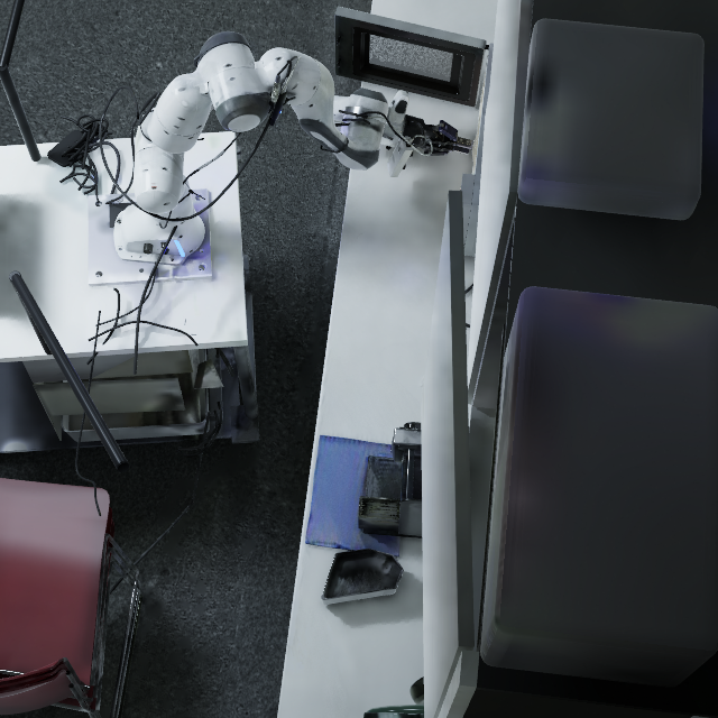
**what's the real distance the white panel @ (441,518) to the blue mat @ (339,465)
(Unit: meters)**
1.22 m.

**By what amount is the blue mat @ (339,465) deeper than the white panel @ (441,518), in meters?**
1.21 m.

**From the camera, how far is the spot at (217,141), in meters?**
3.56 m.

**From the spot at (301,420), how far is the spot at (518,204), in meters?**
2.37 m.

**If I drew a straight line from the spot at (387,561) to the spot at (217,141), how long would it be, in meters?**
1.24 m.

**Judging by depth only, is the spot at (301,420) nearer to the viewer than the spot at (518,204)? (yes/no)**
No.

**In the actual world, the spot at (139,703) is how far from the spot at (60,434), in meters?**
0.79 m.

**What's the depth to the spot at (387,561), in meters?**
2.93 m.

